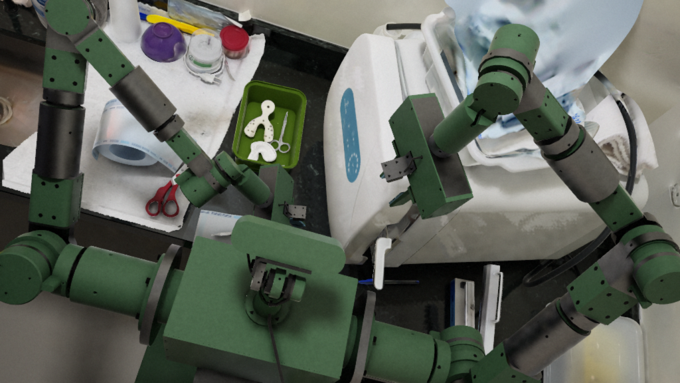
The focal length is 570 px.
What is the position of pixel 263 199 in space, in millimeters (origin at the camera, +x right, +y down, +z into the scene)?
(-140, 15, 1051)

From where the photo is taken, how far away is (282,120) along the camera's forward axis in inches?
56.12

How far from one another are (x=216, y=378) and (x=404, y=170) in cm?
52.0

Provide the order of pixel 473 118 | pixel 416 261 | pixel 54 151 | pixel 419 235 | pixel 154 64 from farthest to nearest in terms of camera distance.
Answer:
1. pixel 154 64
2. pixel 416 261
3. pixel 419 235
4. pixel 54 151
5. pixel 473 118

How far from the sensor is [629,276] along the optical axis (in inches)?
29.50

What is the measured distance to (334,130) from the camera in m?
1.21

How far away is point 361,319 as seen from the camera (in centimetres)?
93.9

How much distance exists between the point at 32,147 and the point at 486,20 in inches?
39.09

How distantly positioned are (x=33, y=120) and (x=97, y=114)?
0.813 feet

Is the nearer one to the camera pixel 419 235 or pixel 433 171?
pixel 433 171

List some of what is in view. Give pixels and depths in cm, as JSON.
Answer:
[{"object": "white cylinder", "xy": [123, 22], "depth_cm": 137.6}, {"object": "black hose", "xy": [635, 156], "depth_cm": 111.6}]

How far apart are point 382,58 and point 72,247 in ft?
2.09

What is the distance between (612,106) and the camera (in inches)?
46.06

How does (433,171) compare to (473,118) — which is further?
(433,171)

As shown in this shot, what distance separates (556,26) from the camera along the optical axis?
1075 mm

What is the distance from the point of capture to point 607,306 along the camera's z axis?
78.6cm

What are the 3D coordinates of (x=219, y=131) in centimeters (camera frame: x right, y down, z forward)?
(-29.1, -14.5, 137.9)

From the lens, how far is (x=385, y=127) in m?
1.02
